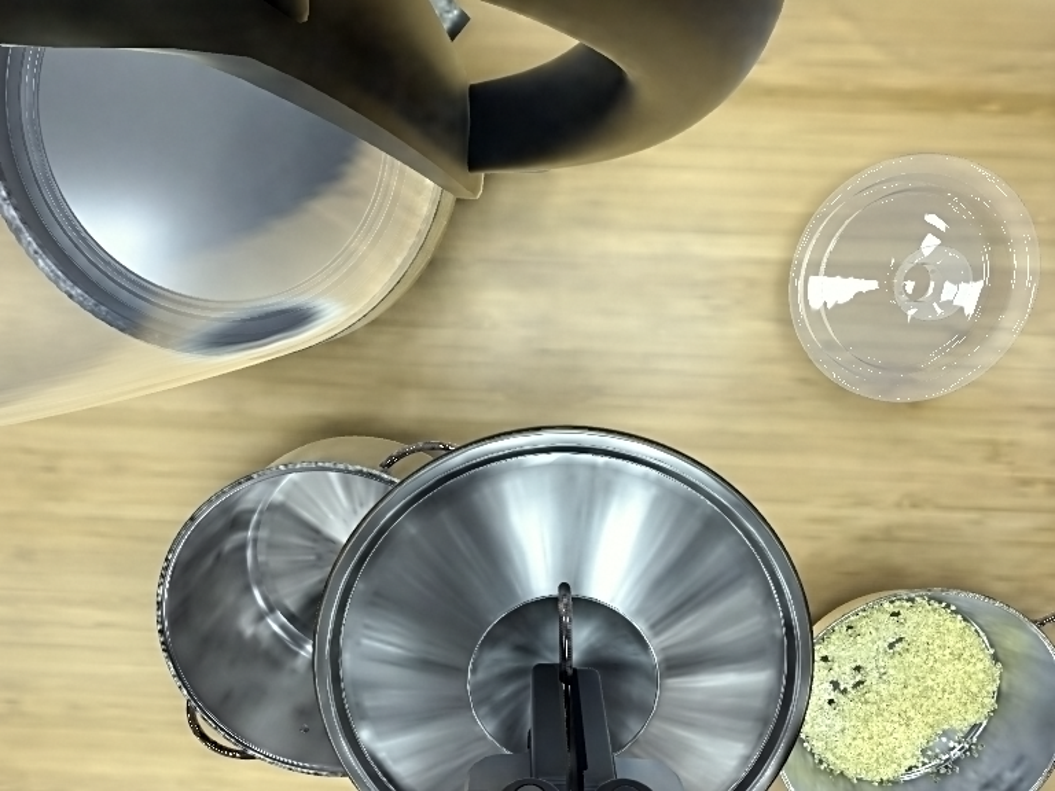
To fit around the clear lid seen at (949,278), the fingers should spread 91 mm.
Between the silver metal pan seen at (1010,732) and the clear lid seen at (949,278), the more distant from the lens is the silver metal pan.
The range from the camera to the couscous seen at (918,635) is 285 mm.
